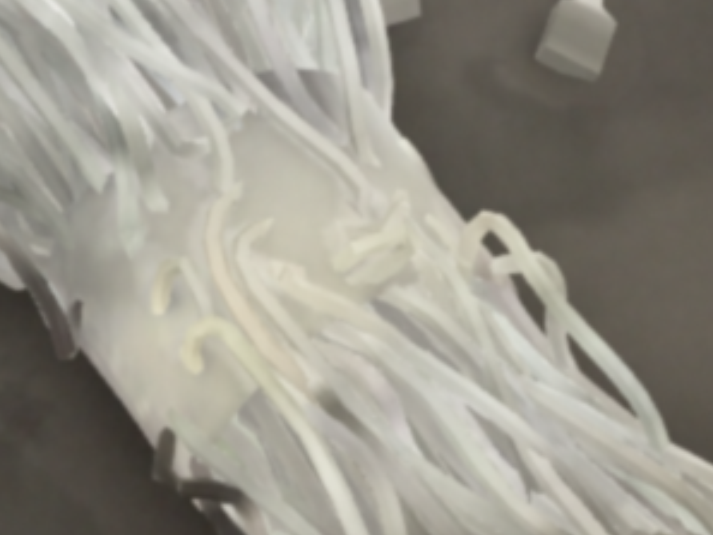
- Tell me if the surface at column 18, row 118 is nearer to the camera than 88cm.
1: No 2: Yes
- 2
- Which is the more faraway one, the surface at column 382, row 113 or the surface at column 644, row 464?
1: the surface at column 644, row 464 2: the surface at column 382, row 113
- 2
- Work out how far the surface at column 123, row 161 is from the camera's viewpoint.
1: 74.5cm 2: 35.7cm 3: 17.1cm
- 2
- Give me the range from the camera to the surface at column 272, row 298.
1: 34.7cm 2: 20.5cm
- 1
- From this vantage point, how far off is the surface at column 58, row 135?
1: 35.8cm 2: 61.7cm
- 1
- For this image, determine the depth of the surface at column 231, row 135.
1: 58.6cm 2: 13.3cm 3: 35.8cm 4: 21.8cm
- 3
- How far is the surface at column 18, row 118 away from the surface at column 58, row 135?
- 0.5cm.
